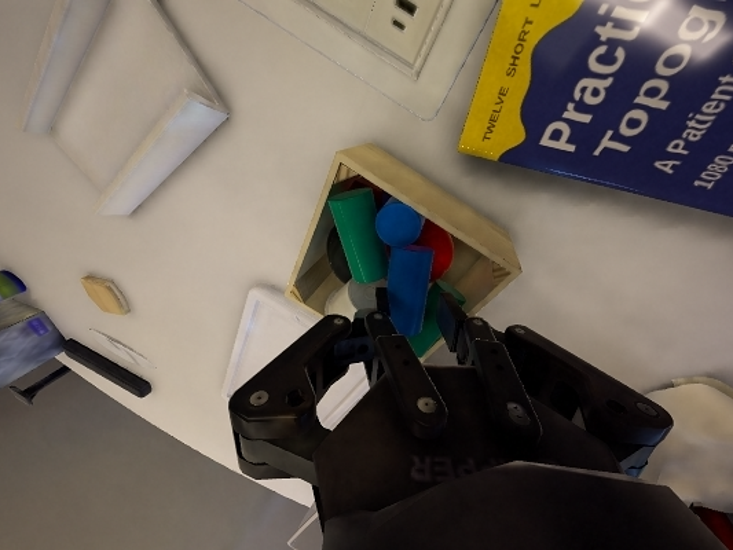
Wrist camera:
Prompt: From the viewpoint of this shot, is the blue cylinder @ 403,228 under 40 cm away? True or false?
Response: True.

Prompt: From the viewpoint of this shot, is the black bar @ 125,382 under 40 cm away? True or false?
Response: False.

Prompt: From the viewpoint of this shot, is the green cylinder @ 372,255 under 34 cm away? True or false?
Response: True.

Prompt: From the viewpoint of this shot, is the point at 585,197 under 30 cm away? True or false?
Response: True.

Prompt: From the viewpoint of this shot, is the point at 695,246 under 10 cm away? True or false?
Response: False.

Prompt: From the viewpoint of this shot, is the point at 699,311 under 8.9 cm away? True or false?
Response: False.

